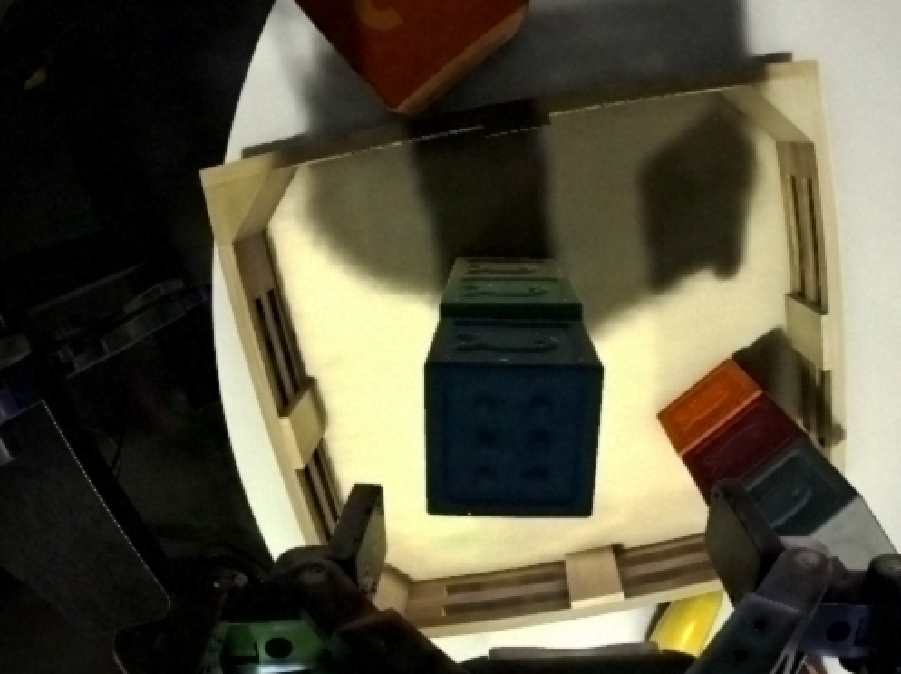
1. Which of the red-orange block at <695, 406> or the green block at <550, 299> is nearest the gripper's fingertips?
The green block
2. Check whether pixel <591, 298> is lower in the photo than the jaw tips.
No
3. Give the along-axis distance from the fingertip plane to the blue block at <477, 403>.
~1 inch
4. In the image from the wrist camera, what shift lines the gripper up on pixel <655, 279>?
Right 3 inches and up 1 inch
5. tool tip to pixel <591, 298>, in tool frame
Right 1 inch, up 0 inches and forward 7 inches
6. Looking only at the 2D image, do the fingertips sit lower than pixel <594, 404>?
Yes
